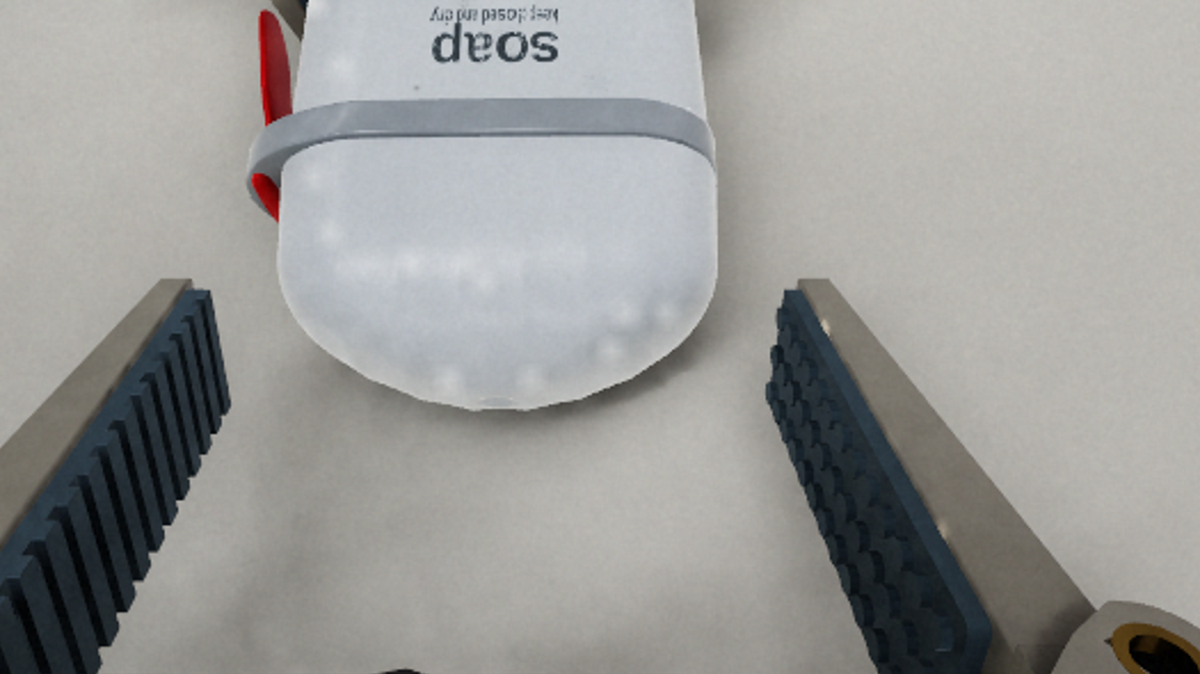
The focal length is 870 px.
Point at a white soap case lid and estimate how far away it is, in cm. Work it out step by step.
Position in the image: (526, 289)
Edges: (279, 274), (717, 274)
Size in pixels = 717 - 279 = 438 px
True size ≈ 6.0 cm
Depth = focal length · true size / size in pixels = 870 · 6.0 / 438 = 11.9 cm
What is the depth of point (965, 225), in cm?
16.2
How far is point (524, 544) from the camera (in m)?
0.141
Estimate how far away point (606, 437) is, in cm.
14.8
